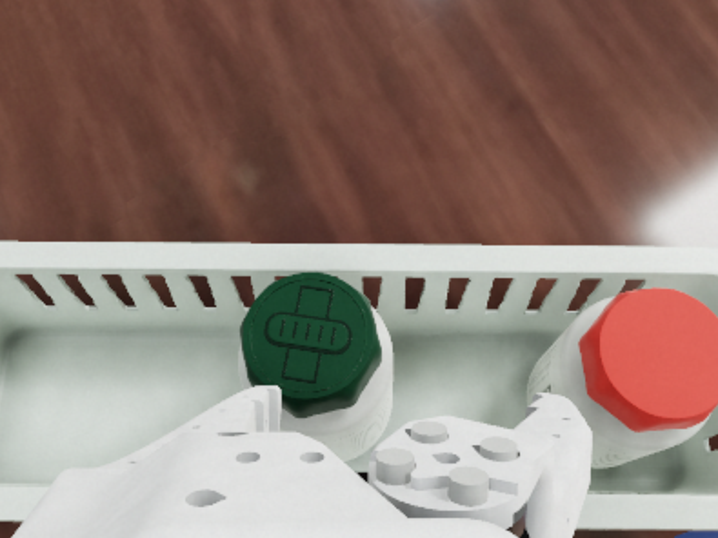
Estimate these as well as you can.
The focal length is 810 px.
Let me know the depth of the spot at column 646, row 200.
31.6 centimetres
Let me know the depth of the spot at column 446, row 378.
28.9 centimetres
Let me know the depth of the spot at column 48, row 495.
11.0 centimetres
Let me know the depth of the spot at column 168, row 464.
10.4 centimetres
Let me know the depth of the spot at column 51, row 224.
31.3 centimetres
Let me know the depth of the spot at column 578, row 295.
30.3 centimetres
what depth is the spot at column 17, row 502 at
22.4 centimetres
